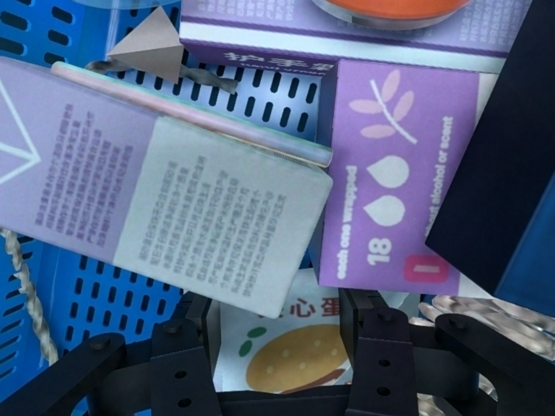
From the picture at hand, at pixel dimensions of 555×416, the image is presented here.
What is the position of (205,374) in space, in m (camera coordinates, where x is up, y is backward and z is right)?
(-0.035, -0.080, -0.015)

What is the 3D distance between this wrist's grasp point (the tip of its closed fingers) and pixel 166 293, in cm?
5.4

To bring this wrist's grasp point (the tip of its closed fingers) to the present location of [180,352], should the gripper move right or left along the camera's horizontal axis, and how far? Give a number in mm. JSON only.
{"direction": "left", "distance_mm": 23}

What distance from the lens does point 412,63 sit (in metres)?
0.119

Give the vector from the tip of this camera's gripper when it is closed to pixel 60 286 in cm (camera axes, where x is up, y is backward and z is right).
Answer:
(0.1, -1.9, -9.7)

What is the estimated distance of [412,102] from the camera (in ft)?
0.362

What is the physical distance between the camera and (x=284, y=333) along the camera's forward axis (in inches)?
5.63

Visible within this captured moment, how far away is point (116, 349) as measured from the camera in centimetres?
10.0

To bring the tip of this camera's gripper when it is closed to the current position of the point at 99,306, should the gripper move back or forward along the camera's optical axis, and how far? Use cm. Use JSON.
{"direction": "forward", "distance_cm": 2.2}

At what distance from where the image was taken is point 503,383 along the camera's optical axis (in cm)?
8.4

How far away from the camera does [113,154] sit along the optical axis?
95 mm

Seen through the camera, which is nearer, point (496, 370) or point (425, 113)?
point (496, 370)

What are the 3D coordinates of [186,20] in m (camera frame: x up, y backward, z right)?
(0.057, -0.117, -0.028)

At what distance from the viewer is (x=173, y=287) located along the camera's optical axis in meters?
0.171

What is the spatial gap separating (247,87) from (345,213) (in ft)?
0.231

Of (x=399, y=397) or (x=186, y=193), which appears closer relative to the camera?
(x=399, y=397)

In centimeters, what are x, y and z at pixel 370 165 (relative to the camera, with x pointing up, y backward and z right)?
(1.3, -11.4, 2.8)

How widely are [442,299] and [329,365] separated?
0.163 feet

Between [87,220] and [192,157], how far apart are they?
0.032m

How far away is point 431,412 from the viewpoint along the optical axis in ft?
0.429

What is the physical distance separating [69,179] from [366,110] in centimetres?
8.2

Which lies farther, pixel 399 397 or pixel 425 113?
pixel 425 113

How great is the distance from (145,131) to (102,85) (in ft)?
0.057

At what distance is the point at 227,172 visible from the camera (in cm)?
9.7

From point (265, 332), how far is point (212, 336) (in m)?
0.025
